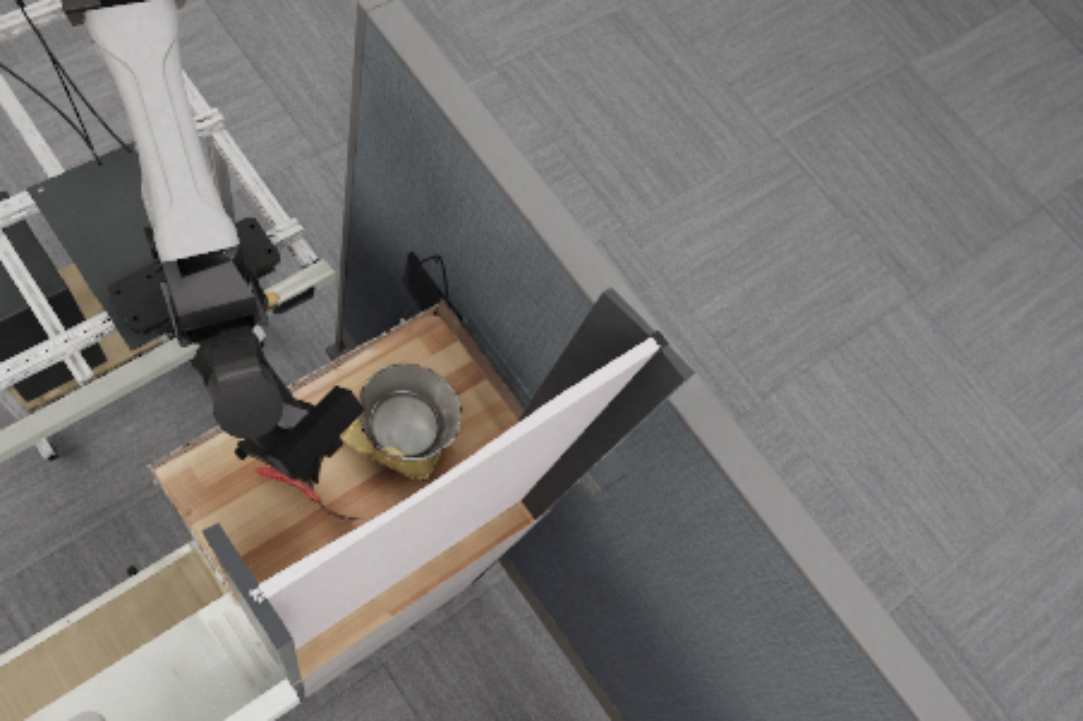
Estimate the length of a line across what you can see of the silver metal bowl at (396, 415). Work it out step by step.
True span: about 11.6 cm
Edge pixels: (408, 364), (408, 462)
Span in the image = 462 - 364 = 98 px
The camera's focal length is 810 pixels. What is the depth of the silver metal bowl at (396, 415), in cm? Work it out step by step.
Depth = focal length * true span / span in the image = 810 * 11.6 / 98 = 95.9 cm
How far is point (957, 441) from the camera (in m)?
1.786
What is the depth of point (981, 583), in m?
1.692
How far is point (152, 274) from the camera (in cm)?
95.8
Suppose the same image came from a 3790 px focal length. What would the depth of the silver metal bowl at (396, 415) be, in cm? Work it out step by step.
Depth = focal length * true span / span in the image = 3790 * 11.6 / 98 = 448.6 cm
